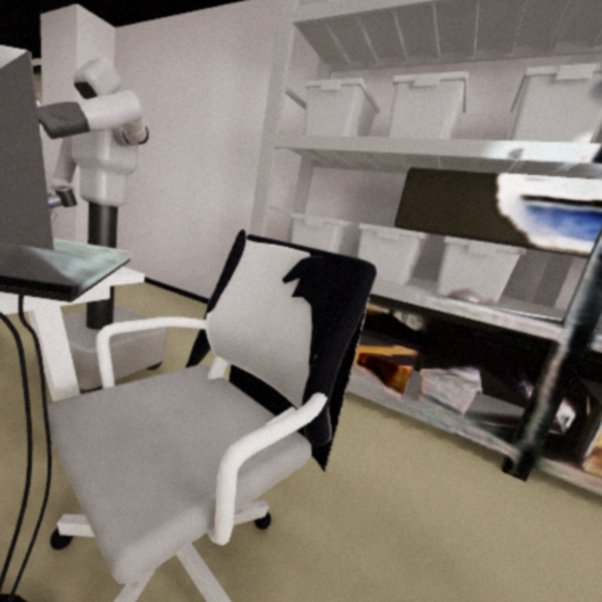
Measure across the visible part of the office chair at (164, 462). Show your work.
Real span ≈ 49.0 cm
Edges: (61, 462), (305, 462)
Span in the image = 305 - 61 = 244 px
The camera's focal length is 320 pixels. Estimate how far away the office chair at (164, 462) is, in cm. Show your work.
Distance from the camera = focal length × real span / span in the image = 320 × 49.0 / 244 = 64.3 cm
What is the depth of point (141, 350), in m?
1.71
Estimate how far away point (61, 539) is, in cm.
86.4
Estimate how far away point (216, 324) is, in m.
0.97
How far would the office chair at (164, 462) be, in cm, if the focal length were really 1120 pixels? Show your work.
Distance from the camera = focal length × real span / span in the image = 1120 × 49.0 / 244 = 224.9 cm
